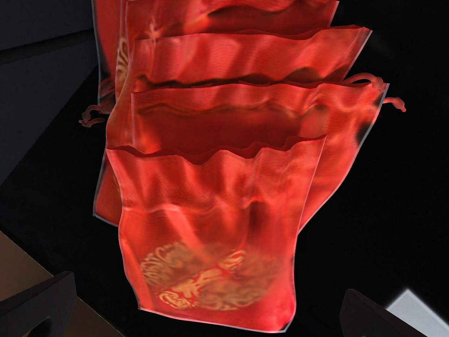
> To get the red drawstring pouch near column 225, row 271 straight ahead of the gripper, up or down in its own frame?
down
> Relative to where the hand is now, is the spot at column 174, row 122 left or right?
left
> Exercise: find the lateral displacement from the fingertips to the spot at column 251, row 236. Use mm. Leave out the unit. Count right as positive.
+19
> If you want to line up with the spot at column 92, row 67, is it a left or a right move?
left
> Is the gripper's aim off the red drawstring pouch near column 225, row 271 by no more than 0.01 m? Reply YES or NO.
NO
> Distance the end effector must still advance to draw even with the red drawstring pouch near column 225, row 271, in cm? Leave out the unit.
4.3
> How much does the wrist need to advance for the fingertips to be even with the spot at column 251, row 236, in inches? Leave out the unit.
1.6
